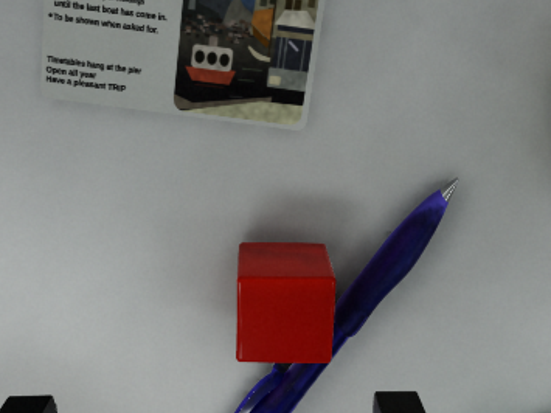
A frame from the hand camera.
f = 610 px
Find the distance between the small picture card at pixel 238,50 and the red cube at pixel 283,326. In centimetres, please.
It's about 8.6 centimetres.

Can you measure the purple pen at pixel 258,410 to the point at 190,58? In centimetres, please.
~12.5 centimetres

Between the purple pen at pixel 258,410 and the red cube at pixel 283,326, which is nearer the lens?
The closer one is the red cube.

